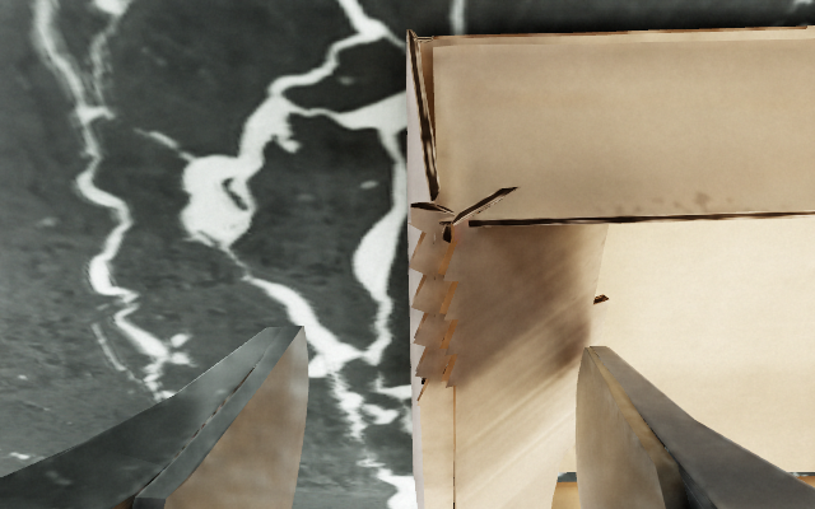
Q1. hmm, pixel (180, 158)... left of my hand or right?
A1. Left.

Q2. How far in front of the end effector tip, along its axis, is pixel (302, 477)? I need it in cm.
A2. About 1.9 cm.

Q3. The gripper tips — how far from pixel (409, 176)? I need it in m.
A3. About 0.023 m.

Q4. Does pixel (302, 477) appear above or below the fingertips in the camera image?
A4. Below.

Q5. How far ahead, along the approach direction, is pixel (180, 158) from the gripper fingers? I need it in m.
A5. About 0.019 m.

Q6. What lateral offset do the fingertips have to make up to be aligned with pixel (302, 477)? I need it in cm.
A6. 3.0 cm to the left.

